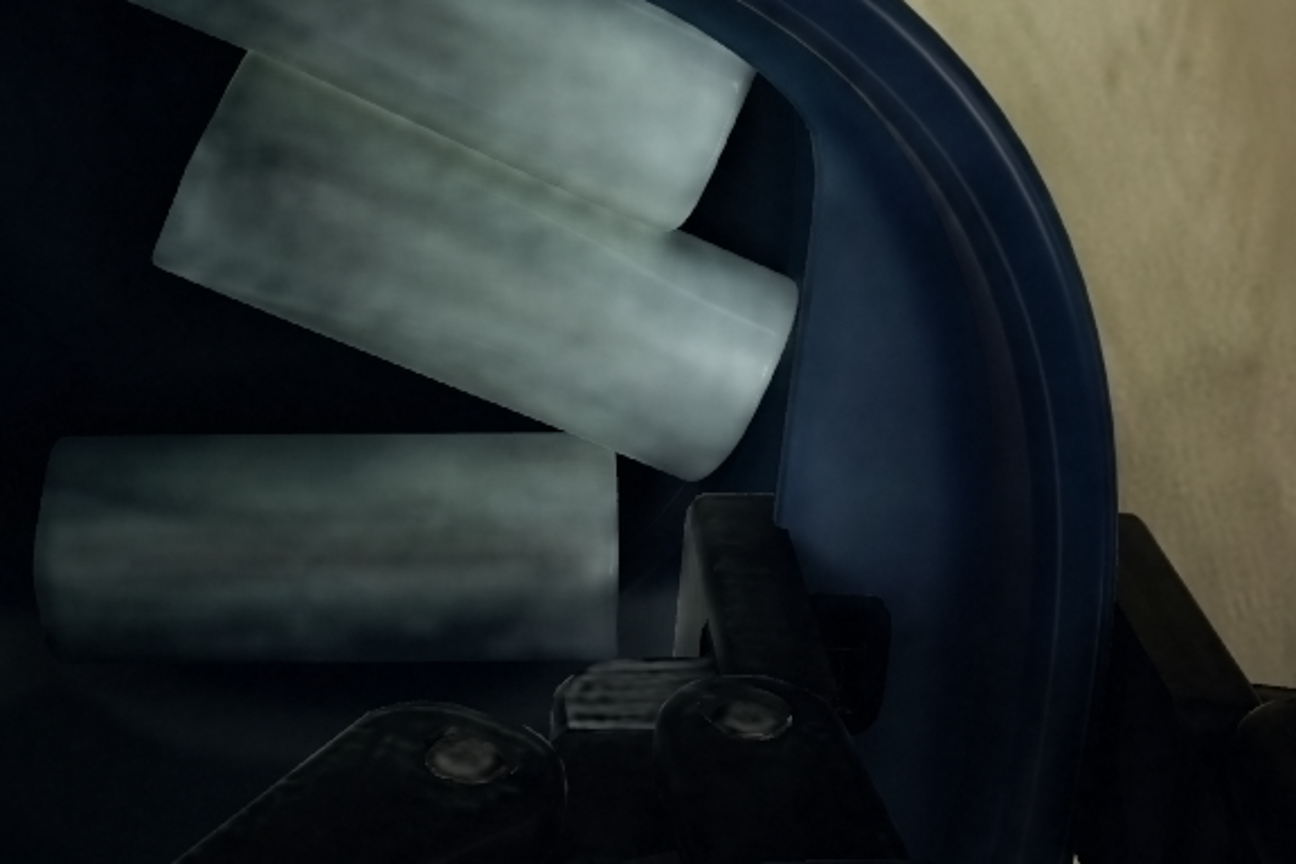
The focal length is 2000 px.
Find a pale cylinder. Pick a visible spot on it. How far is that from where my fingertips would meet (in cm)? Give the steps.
Where the fingertips would meet: pixel (889, 595), depth ≈ 17.1 cm
Pale cylinder: pixel (446, 271), depth ≈ 25.0 cm
Ahead = object depth - fingertip depth = 25.0 - 17.1 = 7.9 cm
Right of the fingertips ≈ -3.8 cm
Down from the fingertips ≈ -3.2 cm
Distance = √(ahead² + right² + down²) = √(7.9² + (-3.8)² + (-3.2)²) = 9.3 cm
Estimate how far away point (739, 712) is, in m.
0.12
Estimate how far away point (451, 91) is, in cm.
24.1
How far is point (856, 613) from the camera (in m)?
0.16
